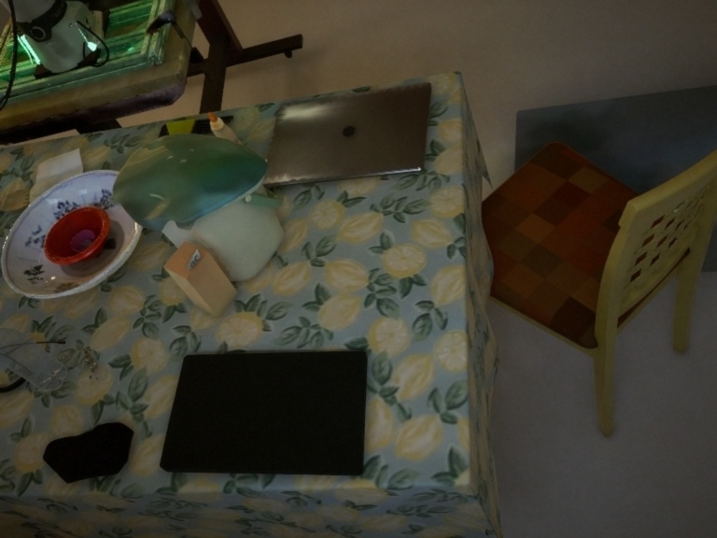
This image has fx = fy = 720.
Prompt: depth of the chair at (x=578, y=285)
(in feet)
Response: Maybe 5.0 ft.

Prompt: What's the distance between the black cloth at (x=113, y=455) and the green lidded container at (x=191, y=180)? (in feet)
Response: About 1.6 ft.

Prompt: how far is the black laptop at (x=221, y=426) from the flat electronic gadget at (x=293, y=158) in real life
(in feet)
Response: roughly 2.0 ft

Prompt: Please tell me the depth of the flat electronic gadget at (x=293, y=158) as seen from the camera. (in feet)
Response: Depth: 5.0 ft.

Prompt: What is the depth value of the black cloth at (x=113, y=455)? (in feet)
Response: I'd estimate 4.0 ft.

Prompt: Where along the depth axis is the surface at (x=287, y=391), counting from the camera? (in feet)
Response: Its depth is about 4.0 ft.

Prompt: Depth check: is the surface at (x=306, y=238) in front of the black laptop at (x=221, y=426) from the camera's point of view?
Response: No.

